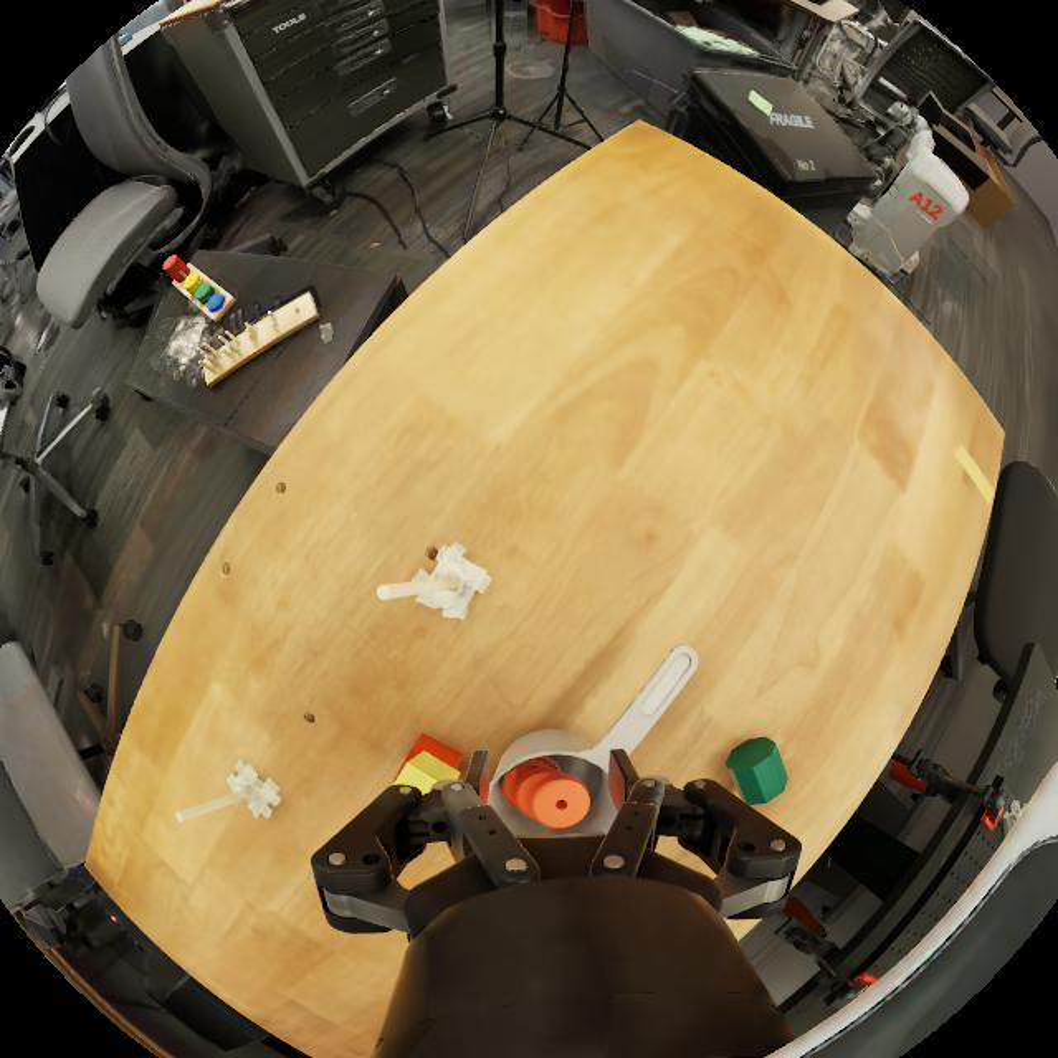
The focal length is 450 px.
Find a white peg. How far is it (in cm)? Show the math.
Location: (455, 582)
Edges: (422, 568), (455, 618)
Size in the image = √((455 - 422)² + (618 - 568)²) = 60 px
Actual size ≈ 4.0 cm
Distance = focal length · actual size / size in the image = 450 · 4.0 / 60 = 30.0 cm
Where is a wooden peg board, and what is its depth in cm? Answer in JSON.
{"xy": [245, 343], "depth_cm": 56.2}
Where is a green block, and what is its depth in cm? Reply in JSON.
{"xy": [746, 766], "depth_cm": 25.4}
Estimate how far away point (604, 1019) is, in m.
0.031
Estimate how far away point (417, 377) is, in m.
0.314
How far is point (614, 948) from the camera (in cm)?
4.5
